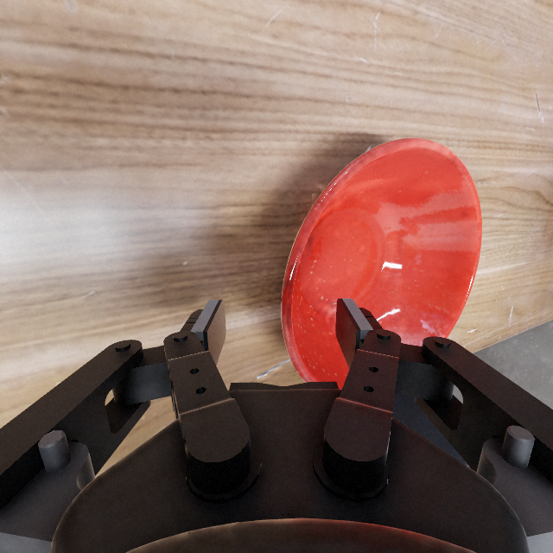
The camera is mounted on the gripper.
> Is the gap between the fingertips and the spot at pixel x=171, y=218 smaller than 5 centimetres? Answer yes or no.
No.
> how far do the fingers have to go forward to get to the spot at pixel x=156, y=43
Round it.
1 inch along the approach axis.
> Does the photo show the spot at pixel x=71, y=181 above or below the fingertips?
In the photo, the spot at pixel x=71, y=181 is above the fingertips.
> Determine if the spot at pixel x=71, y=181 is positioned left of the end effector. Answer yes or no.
Yes.
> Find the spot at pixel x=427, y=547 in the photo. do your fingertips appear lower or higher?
In the photo, the fingertips appear higher than the spot at pixel x=427, y=547.
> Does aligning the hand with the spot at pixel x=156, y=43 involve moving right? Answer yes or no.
No.
